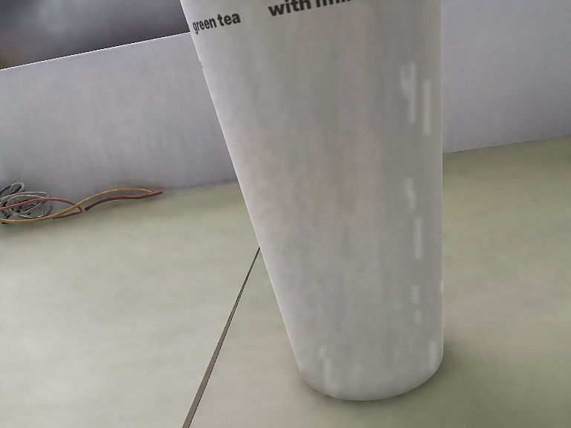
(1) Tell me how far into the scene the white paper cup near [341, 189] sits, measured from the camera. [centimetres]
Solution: Around 17.3 cm
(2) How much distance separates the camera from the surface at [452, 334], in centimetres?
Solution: Around 23.7 cm
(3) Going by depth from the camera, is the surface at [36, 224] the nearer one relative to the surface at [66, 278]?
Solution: No
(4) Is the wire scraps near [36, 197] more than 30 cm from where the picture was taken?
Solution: Yes
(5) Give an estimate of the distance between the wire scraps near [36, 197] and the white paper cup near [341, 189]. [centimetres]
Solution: Around 41.6 cm
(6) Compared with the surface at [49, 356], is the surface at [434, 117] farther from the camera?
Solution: No
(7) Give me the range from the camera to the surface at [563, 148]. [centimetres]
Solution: Around 43.6 cm
